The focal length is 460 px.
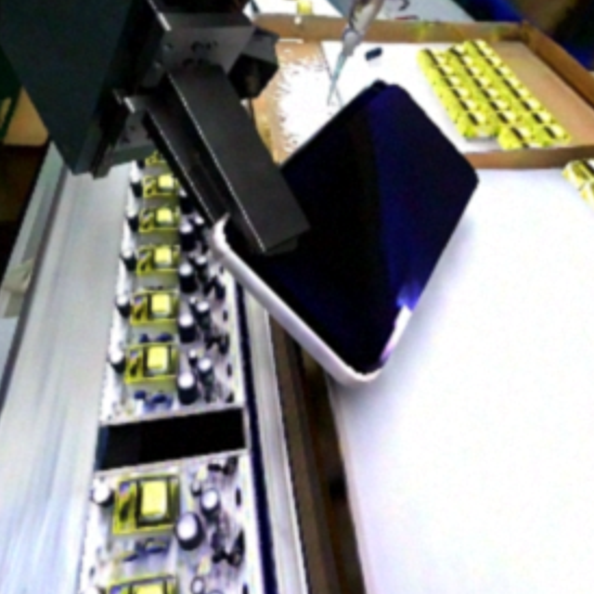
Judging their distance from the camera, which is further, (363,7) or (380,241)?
(363,7)

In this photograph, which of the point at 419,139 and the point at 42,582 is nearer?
the point at 42,582

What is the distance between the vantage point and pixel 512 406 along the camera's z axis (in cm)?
20.4

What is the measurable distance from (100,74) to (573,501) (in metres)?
0.234

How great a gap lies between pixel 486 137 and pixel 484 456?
1.003 ft

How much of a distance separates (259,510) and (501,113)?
0.362m

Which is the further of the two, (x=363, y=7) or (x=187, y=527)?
(x=363, y=7)

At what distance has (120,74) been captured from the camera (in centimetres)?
15.7

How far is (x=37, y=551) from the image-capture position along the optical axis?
0.206 metres

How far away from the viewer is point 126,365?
239 mm

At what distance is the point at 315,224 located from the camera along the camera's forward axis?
0.173 meters

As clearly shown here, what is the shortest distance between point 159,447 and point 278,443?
0.129 metres

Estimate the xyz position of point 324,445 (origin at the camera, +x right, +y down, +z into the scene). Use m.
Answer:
(0.013, 0.067, 0.235)

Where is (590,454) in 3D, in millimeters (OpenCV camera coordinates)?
(118, 60, 199)

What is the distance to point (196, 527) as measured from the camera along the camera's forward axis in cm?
20.0

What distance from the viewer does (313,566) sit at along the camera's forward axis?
19.3cm

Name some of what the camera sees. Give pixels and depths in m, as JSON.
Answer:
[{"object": "circuit board panel", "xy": [144, 586], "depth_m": 0.193}, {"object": "black phone", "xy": [389, 163], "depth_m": 0.212}]

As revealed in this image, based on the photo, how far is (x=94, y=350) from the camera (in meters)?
0.258
